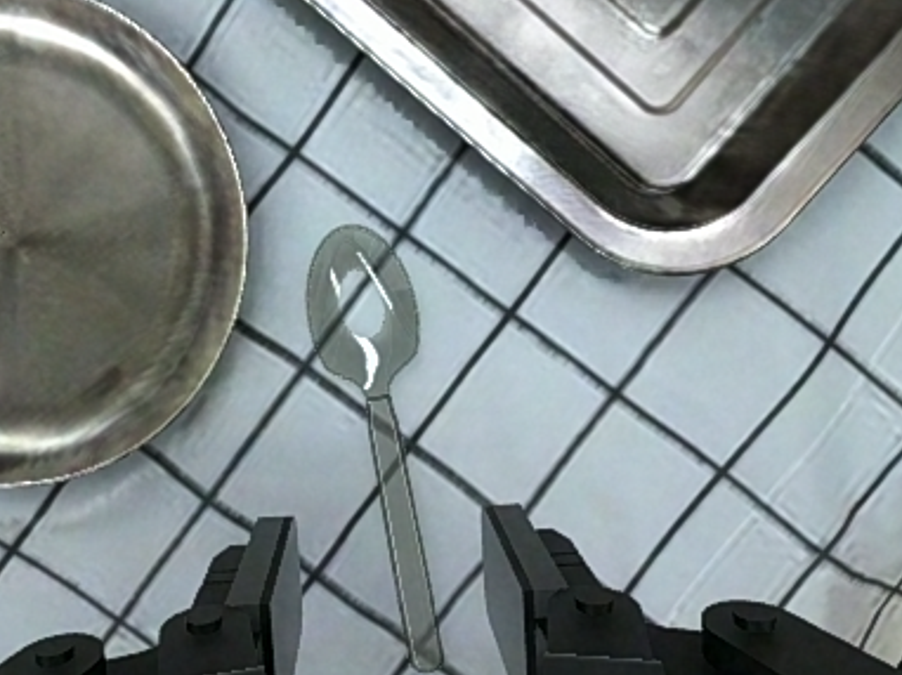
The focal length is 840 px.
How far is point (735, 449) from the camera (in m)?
0.237
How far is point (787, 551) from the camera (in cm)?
24.0
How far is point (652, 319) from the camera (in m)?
0.236
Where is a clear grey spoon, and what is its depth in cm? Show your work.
Location: (336, 253)
Endpoints: (347, 224), (422, 672)
Size in pixels = √((422 - 347)² + (672 - 224)²) = 454 px
Real size ≈ 13.4 cm
Depth = focal length × real size / size in pixels = 840 × 13.4 / 454 = 24.8 cm
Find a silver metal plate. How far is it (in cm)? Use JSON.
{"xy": [46, 182], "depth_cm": 23.4}
